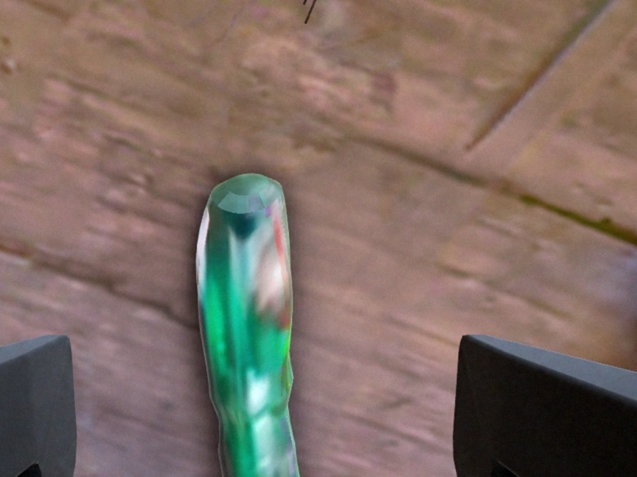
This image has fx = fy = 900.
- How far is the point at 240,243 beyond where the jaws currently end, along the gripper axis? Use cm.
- around 8.1 cm
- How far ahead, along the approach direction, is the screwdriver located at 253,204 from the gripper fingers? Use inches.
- around 3.3 in
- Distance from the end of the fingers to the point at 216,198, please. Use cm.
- around 8.9 cm
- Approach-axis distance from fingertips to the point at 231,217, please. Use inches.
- around 3.2 in
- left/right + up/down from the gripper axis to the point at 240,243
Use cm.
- left 0.4 cm / down 1.5 cm
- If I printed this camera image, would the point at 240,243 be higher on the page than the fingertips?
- yes
